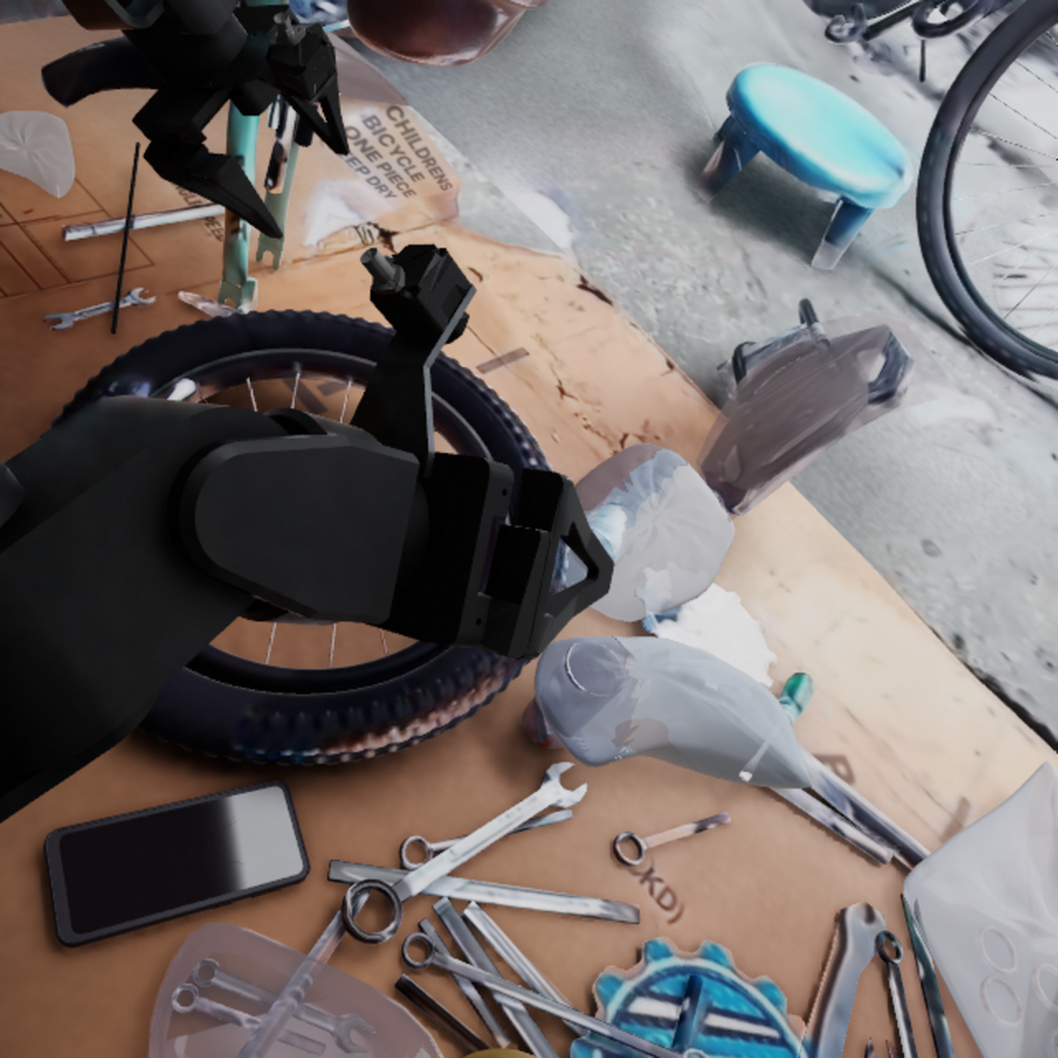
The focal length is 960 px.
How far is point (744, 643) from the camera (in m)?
0.973
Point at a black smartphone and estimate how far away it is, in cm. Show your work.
Pixel: (151, 881)
Edge pixels: (157, 806), (187, 915)
Apparent size = √((187 - 157)² + (915 - 806)²) = 113 px
Real size ≈ 7.7 cm
Depth = focal length · real size / apparent size = 960 · 7.7 / 113 = 65.4 cm
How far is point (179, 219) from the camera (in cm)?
103.8
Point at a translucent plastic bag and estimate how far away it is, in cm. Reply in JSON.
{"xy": [614, 688], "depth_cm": 74.9}
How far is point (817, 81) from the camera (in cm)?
166.6
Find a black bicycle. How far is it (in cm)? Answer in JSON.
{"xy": [946, 276], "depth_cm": 154.2}
